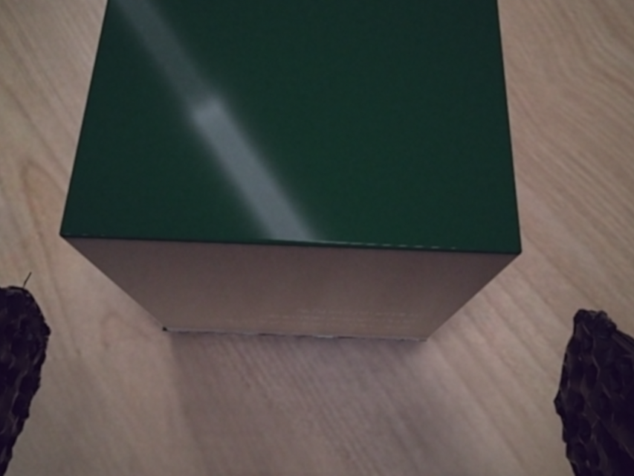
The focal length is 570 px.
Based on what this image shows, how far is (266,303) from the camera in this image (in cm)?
12.5

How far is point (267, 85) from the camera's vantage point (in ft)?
0.33

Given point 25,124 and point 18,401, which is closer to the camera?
point 18,401

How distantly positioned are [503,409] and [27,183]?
0.15 metres

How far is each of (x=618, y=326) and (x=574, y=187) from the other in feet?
0.14

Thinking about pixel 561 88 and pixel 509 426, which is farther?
pixel 561 88

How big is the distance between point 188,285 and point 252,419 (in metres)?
0.06

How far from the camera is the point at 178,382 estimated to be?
15.5 cm

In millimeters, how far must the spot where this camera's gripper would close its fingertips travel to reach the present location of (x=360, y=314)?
35

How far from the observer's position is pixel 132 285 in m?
0.12

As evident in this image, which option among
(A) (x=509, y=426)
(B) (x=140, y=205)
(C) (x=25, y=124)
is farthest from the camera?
(C) (x=25, y=124)

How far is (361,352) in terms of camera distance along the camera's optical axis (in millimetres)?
159

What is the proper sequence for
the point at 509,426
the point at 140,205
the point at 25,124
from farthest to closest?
1. the point at 25,124
2. the point at 509,426
3. the point at 140,205

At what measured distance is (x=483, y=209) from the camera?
0.09m

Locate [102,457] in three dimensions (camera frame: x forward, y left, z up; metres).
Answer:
(0.148, 0.056, -0.057)

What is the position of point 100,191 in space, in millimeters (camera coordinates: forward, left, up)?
(91, 35, 8)

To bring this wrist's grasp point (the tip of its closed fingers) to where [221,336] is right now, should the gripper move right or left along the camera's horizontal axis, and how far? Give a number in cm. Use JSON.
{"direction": "left", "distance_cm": 2.4}

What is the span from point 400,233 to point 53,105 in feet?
0.47

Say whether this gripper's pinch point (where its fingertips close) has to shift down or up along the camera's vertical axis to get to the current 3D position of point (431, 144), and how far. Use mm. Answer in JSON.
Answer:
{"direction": "up", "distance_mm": 31}

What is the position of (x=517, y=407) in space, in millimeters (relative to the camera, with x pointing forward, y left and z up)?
(154, -54, -46)

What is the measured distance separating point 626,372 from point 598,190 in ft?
0.36

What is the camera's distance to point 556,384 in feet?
0.51

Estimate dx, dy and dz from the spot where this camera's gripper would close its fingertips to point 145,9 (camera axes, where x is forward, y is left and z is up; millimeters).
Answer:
(5, 29, 58)

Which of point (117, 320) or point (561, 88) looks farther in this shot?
point (561, 88)

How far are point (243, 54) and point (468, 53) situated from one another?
4.0cm

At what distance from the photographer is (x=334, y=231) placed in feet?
0.29

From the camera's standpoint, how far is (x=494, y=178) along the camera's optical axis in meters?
0.09
